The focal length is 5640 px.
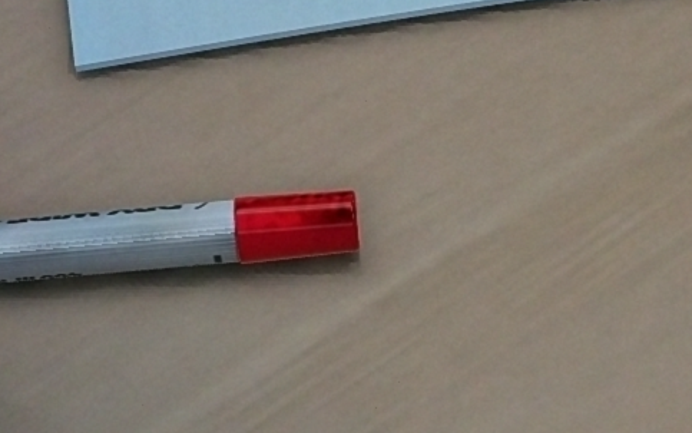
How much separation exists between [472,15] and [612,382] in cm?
15.1

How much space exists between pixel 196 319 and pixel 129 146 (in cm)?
7.2

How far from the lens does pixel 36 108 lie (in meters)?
1.504

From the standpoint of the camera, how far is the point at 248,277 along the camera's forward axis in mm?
1446

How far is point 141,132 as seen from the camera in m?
1.492

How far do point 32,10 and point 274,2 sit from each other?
0.222 feet

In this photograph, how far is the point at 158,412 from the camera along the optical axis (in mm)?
1411

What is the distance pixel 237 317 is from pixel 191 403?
3.3cm

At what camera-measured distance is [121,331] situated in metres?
1.434

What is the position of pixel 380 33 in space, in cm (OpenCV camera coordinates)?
(0.9, -4.9, 151.4)

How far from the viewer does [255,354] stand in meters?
1.423

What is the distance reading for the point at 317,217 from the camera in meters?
1.437

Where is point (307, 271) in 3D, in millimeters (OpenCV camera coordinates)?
(-10, 14, 1445)

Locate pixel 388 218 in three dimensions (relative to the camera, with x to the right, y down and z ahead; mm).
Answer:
(11, 1, 1458)

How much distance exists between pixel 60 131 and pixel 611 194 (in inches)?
5.91

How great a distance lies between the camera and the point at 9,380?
56.08 inches

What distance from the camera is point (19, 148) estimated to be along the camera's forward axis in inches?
58.74
